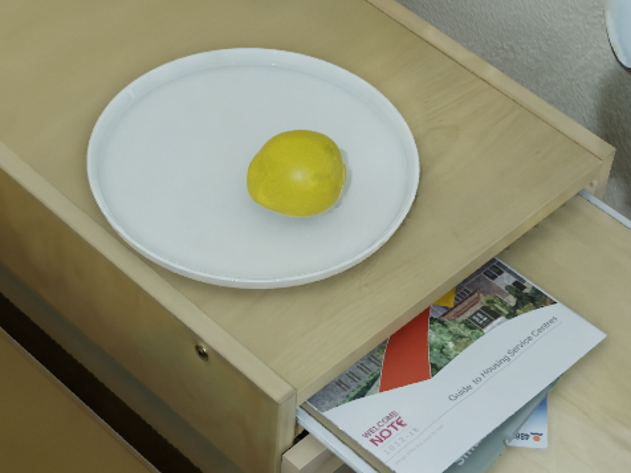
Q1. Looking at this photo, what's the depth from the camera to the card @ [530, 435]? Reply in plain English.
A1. 1.16 metres from the camera.

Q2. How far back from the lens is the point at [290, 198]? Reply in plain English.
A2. I'd say 1.20 metres.

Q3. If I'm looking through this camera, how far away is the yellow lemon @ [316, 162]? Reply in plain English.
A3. Estimated at 1.20 metres.

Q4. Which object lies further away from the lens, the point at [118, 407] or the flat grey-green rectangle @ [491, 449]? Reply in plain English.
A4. The point at [118, 407] is farther.

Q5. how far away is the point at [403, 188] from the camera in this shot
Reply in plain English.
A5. Roughly 1.26 metres from the viewpoint.

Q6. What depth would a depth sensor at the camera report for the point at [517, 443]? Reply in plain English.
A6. Depth: 1.15 metres.

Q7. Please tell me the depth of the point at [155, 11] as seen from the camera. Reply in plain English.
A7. I'd estimate 1.41 metres.

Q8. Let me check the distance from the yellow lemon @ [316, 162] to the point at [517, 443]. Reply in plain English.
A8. roughly 0.26 metres

